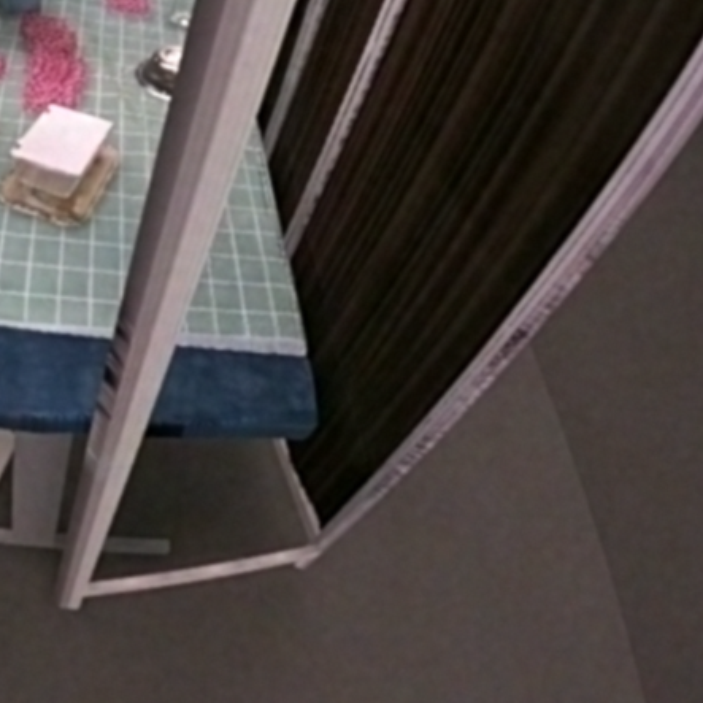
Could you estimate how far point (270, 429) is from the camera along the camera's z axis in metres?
0.82

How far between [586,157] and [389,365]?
493mm

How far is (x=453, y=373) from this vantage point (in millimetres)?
1035

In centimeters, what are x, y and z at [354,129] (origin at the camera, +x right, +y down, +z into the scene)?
(1.1, -36.4, 114.7)

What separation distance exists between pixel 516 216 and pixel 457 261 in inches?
5.05

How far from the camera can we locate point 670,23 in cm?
63.6

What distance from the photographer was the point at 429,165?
3.289 feet

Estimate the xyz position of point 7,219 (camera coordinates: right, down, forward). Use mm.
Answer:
(-434, -158, 821)

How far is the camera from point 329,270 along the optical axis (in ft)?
4.22

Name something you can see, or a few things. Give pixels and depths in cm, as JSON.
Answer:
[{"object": "container", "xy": [49, 148], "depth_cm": 83.4}]

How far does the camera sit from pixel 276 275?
37.22 inches

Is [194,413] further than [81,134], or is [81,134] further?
[81,134]

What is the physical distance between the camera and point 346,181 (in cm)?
120.1

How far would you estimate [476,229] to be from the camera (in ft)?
3.07

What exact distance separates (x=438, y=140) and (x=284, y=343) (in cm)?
36.1

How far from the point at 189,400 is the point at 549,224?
0.47 metres

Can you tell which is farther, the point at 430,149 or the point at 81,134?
the point at 430,149

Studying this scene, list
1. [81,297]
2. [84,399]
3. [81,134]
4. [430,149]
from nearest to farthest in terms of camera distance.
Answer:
[84,399]
[81,297]
[81,134]
[430,149]
